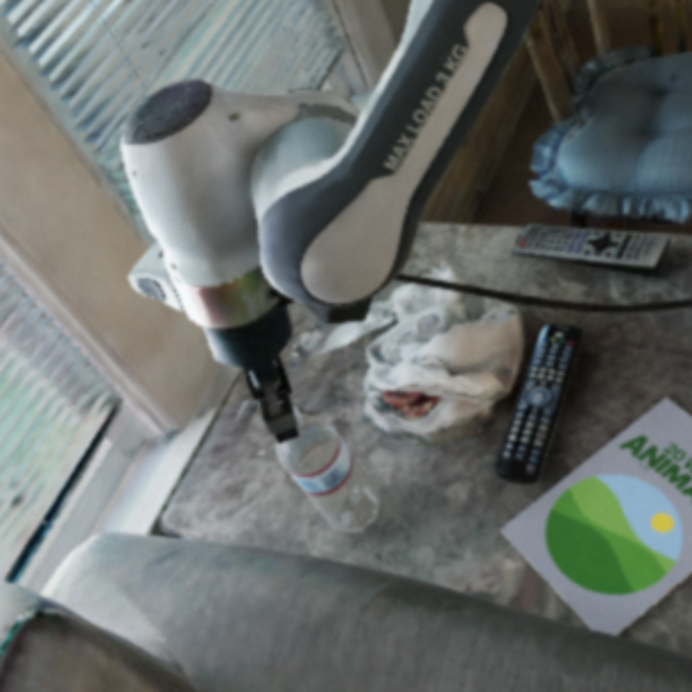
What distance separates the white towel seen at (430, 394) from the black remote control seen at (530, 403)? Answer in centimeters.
~11.1 centimeters
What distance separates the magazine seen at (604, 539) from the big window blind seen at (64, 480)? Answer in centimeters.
~63.1 centimeters
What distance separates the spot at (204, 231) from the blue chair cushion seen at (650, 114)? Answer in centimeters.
~99.5 centimeters
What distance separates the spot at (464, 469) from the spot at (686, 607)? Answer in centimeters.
~26.5 centimeters
